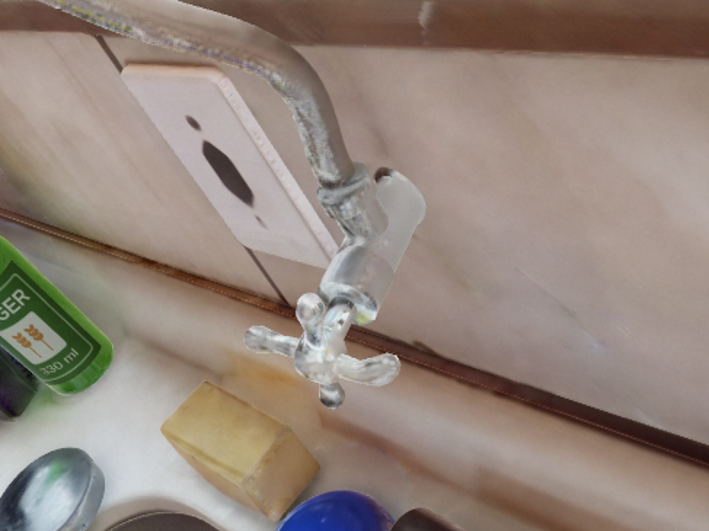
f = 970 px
Measured from the camera, the metallic tap near (x=376, y=223) is 36.6 cm away.
The distance between the camera and the spot at (x=184, y=326) comes out to 68.6 cm.
Looking through the camera, the spot at (x=13, y=274) is about 68.1 cm away.
Seen from the camera, the spot at (x=120, y=213) lies at a depth of 65.9 cm.
By my estimate, the spot at (x=42, y=486) is 65.8 cm from the camera.
The distance from the camera to the spot at (x=370, y=517) is 52.2 cm.
